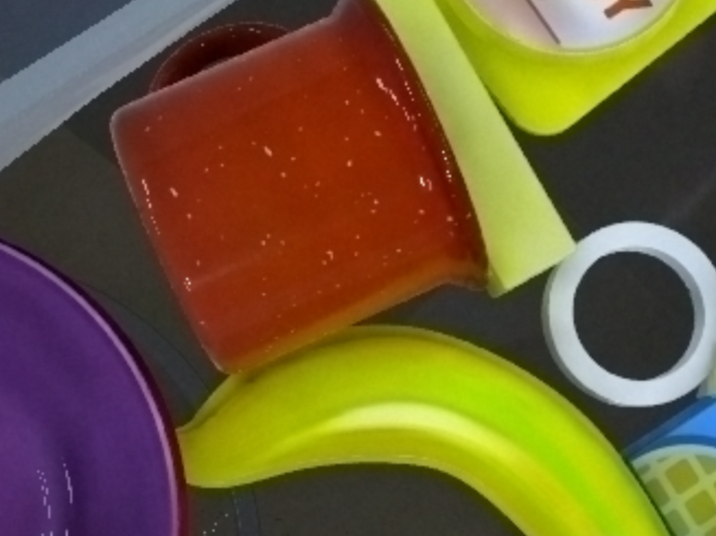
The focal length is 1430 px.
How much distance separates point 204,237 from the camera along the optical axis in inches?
14.05

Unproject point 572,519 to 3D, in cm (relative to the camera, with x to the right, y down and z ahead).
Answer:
(6.0, 7.1, 40.5)

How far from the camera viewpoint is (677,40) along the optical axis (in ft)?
1.484

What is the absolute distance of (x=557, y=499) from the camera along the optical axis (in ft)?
1.330

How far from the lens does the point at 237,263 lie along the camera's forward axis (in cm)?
35.9

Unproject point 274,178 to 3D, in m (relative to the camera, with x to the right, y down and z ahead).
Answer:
(-0.021, -0.022, 0.358)

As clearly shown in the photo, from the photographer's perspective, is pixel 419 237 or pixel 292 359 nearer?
pixel 419 237

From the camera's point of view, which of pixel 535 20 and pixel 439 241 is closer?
pixel 439 241

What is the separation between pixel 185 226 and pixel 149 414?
0.048 metres

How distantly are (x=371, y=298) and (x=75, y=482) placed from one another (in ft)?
0.348

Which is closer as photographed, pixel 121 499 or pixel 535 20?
pixel 121 499

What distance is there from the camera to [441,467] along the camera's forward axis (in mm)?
404

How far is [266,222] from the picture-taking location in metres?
0.358

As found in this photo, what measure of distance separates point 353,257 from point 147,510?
88mm

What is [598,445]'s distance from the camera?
16.11 inches

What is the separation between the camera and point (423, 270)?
1.239 ft

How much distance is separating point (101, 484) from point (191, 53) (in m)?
0.132
